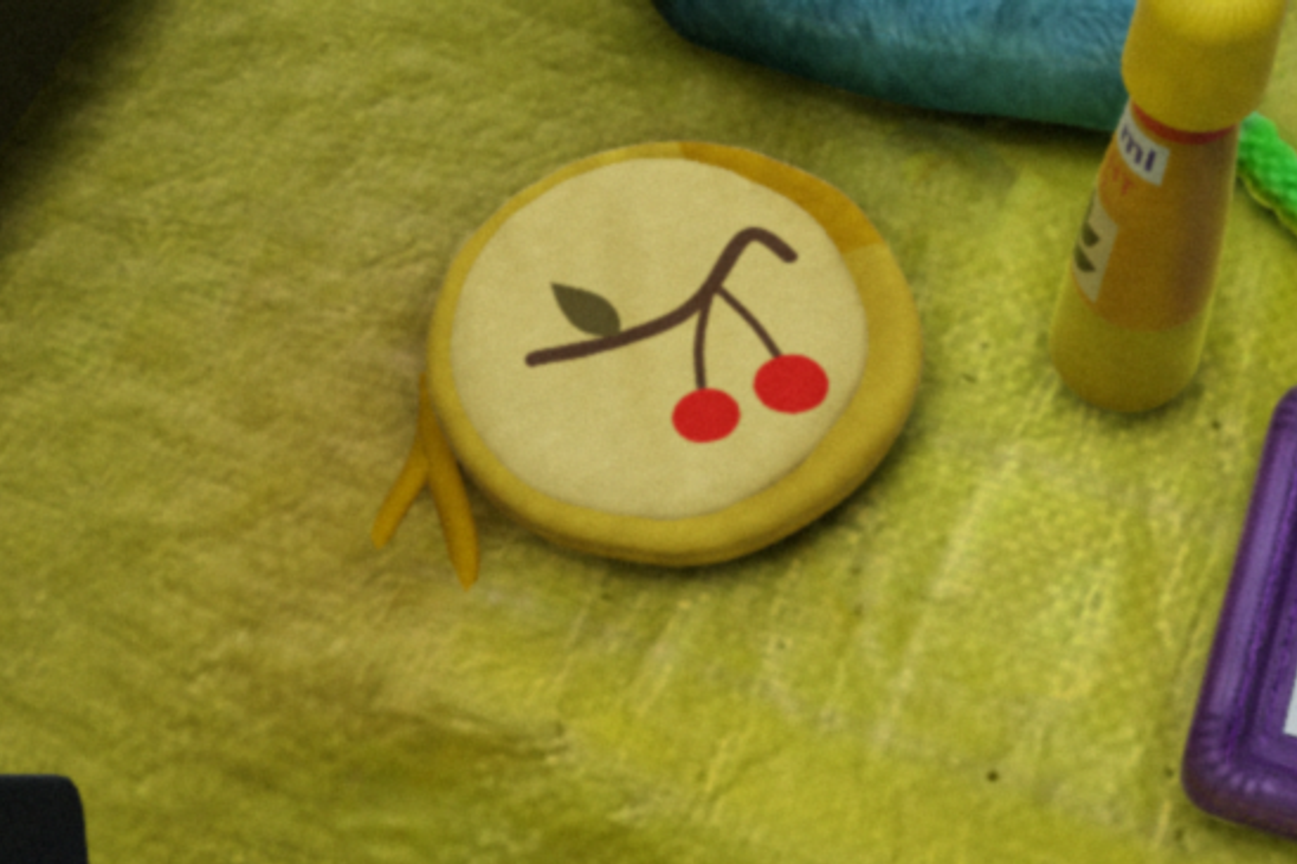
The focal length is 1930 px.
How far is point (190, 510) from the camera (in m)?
0.376
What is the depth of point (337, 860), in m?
0.340
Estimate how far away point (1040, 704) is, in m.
0.364
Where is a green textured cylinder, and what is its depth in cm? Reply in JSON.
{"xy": [1265, 162], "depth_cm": 40.4}
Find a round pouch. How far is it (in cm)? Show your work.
Pixel: (654, 408)
Edges: (417, 382), (920, 326)
Span in the image = √((920 - 417)² + (382 - 326)²) = 506 px
Physical span ≈ 9.9 cm
Depth = focal length × physical span / span in the image = 1930 × 9.9 / 506 = 37.8 cm
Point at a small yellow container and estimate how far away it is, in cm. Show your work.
Pixel: (1137, 237)
Edges: (1072, 242), (1218, 277)
Span in the image = √((1218 - 1072)² + (277 - 242)²) = 150 px
Physical span ≈ 2.8 cm
Depth = focal length × physical span / span in the image = 1930 × 2.8 / 150 = 36.0 cm
